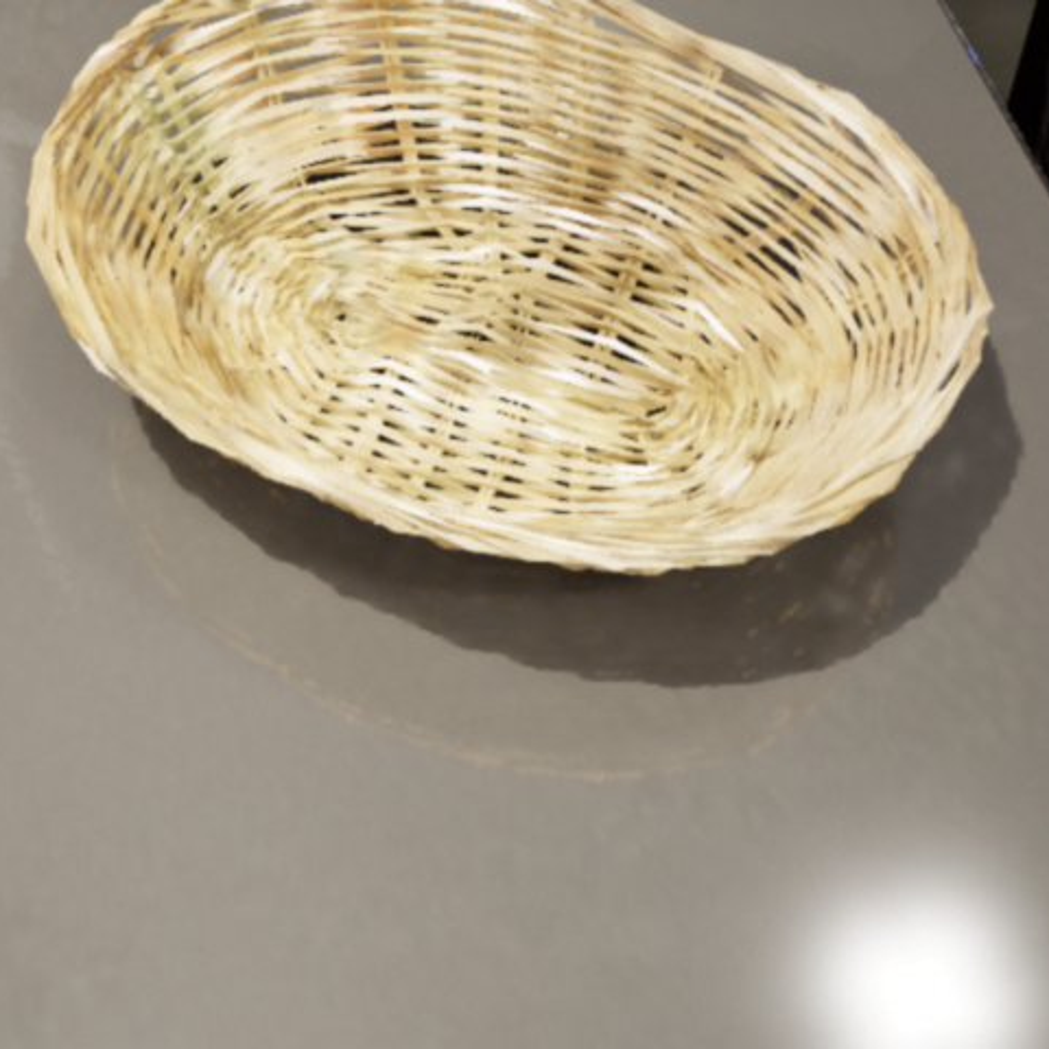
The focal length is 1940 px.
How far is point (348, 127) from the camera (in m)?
0.515
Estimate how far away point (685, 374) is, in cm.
48.7
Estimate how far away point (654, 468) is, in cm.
47.2
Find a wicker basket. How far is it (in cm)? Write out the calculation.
Pixel: (846, 407)
Opposite edges: (48, 287), (985, 287)
Size in pixels = 985 − 48 = 937 px
Real size ≈ 21.1 cm
Distance = focal length × real size / size in pixels = 1940 × 21.1 / 937 = 43.7 cm
